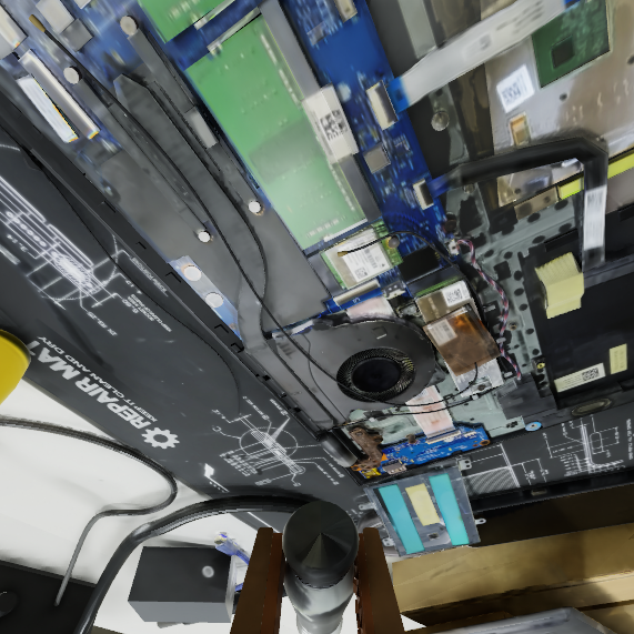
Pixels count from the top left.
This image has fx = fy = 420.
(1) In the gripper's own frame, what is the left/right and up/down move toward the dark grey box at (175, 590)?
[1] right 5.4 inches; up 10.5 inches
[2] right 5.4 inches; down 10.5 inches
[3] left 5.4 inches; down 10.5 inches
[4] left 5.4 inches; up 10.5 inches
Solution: 3
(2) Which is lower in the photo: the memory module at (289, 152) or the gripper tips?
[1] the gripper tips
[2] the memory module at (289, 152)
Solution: 1
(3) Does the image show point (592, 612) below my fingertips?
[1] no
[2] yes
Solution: 2
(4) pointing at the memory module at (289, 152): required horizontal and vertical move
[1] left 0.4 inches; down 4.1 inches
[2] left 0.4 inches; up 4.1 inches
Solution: 2
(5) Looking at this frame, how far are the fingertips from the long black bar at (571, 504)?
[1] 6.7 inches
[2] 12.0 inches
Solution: 2
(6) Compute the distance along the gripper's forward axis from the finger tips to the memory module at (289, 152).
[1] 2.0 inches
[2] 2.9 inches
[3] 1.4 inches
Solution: 2
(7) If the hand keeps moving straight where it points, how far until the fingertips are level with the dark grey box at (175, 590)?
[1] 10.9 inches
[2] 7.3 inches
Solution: 2
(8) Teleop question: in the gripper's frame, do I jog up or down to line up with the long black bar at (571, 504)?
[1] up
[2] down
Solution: 2
